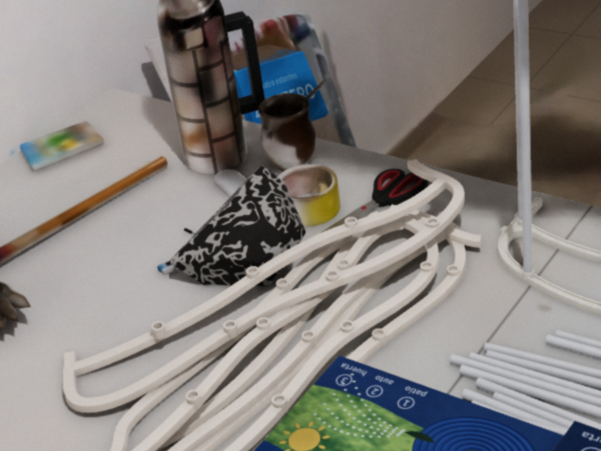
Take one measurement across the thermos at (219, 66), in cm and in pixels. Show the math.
Actual size ≈ 14.4 cm
Edge pixels: (167, 77), (258, 59)
Size in the image = √((258 − 167)² + (77 − 59)²) = 93 px
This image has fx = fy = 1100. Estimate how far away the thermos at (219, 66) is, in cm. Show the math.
Distance from the camera = focal length × actual size / size in the image = 1100 × 14.4 / 93 = 170.3 cm
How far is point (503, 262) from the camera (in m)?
1.434
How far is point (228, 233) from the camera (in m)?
1.455
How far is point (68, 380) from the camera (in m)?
1.343
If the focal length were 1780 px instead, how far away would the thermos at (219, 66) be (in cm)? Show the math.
Distance from the camera = focal length × actual size / size in the image = 1780 × 14.4 / 93 = 275.6 cm
